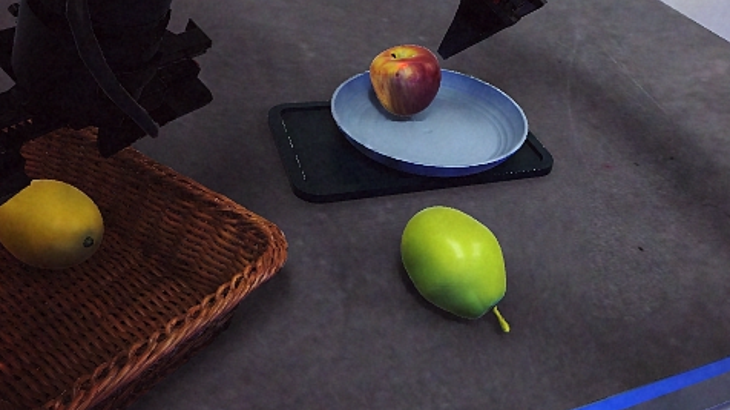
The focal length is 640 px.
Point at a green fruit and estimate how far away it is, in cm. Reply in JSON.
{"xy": [471, 275], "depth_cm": 43.7}
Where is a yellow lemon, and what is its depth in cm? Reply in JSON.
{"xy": [69, 229], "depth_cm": 40.4}
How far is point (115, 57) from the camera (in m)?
0.281
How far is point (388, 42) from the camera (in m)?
0.851
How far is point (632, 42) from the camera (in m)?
0.995
